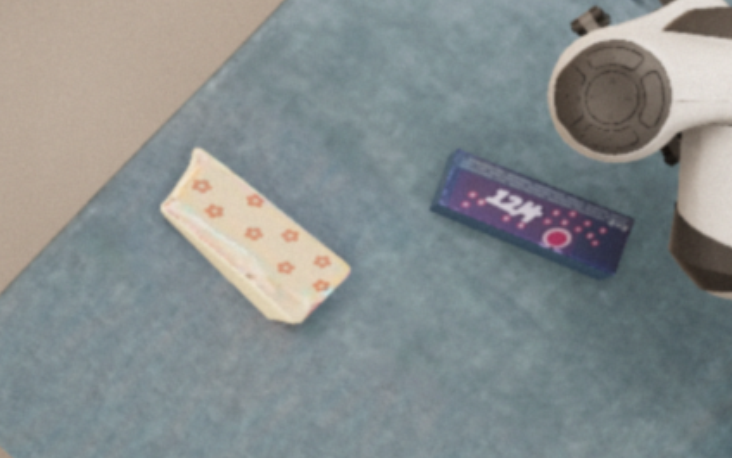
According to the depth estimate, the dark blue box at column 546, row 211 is 1.10 meters from the camera.
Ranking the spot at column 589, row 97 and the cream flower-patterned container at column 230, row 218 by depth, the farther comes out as the cream flower-patterned container at column 230, row 218.
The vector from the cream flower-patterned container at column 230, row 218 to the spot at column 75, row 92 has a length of 0.84 meters.
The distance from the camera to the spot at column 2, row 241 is 1.78 meters.
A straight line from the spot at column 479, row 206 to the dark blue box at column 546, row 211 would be 0.06 meters long.
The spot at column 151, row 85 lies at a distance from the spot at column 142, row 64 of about 0.03 meters.
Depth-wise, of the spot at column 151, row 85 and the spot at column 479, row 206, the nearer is the spot at column 479, row 206.
